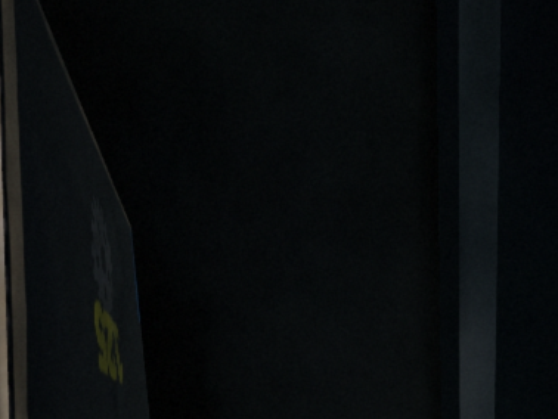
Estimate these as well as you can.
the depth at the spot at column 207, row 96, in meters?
The camera is 0.298 m from the spot at column 207, row 96.
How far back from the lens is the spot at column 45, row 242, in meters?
Somewhere near 0.091 m.
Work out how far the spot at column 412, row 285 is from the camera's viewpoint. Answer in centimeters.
The camera is 33.6 cm from the spot at column 412, row 285.
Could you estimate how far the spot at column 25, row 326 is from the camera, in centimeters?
Around 7.5 cm.
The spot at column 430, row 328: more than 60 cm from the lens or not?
No
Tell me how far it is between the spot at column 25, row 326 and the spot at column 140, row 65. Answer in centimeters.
Roughly 23.3 cm in a straight line.
